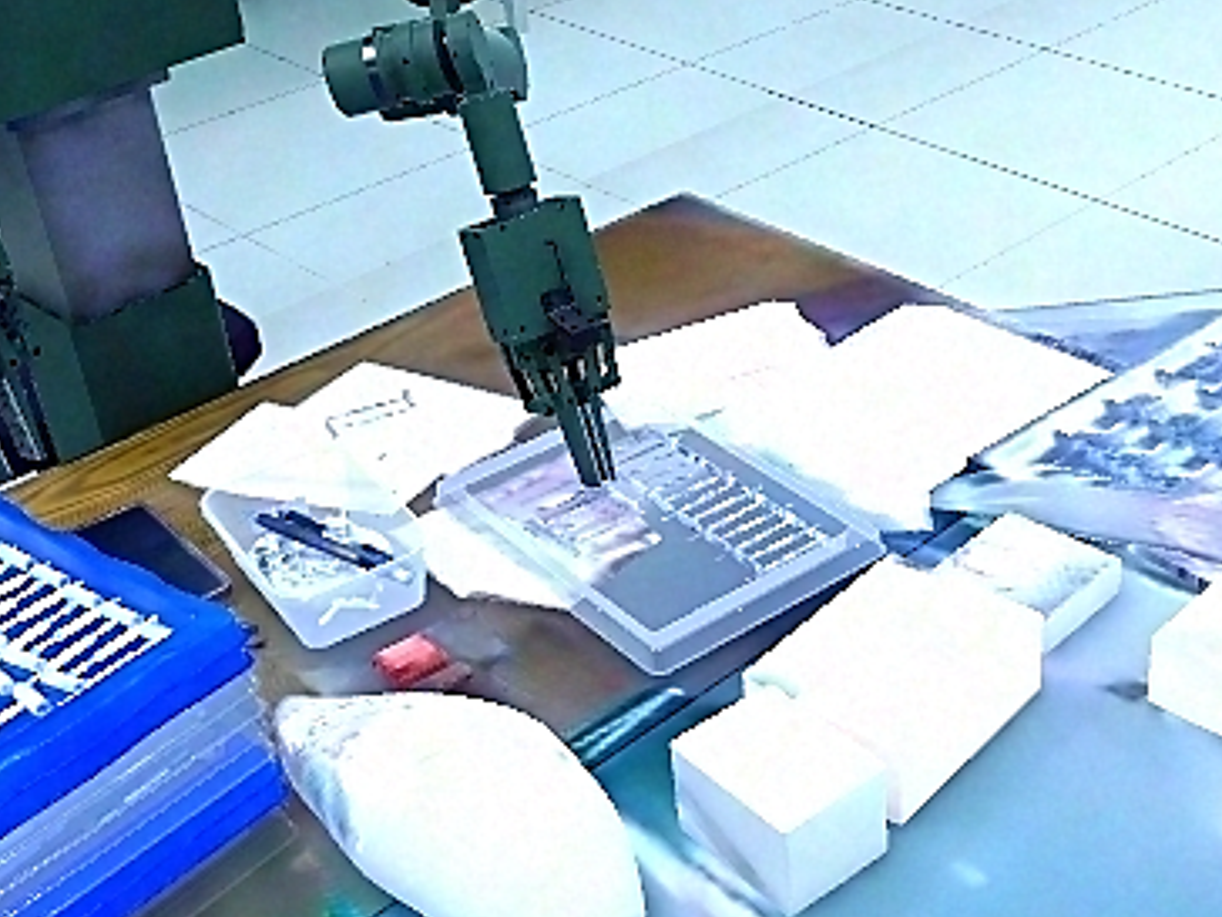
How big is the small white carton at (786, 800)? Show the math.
Actual size ≈ 13.7 cm
Edge pixels: (695, 725), (865, 865)
Size in pixels = √((865 - 695)² + (865 - 725)²) = 220 px
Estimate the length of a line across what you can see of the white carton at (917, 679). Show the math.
Actual size ≈ 14.3 cm
Edge pixels: (836, 598), (983, 745)
Size in pixels = √((983 - 836)² + (745 - 598)²) = 208 px
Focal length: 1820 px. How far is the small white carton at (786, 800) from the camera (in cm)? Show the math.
Distance from the camera = focal length × actual size / size in pixels = 1820 × 13.7 / 220 = 113.3 cm
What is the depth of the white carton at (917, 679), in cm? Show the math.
Distance from the camera = focal length × actual size / size in pixels = 1820 × 14.3 / 208 = 125.1 cm
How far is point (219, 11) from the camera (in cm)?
160.3
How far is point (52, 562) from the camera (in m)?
1.164
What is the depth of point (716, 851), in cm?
114.9
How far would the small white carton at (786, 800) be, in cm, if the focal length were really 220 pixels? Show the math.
Distance from the camera = focal length × actual size / size in pixels = 220 × 13.7 / 220 = 13.7 cm
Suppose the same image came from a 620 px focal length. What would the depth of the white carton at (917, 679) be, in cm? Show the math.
Distance from the camera = focal length × actual size / size in pixels = 620 × 14.3 / 208 = 42.6 cm
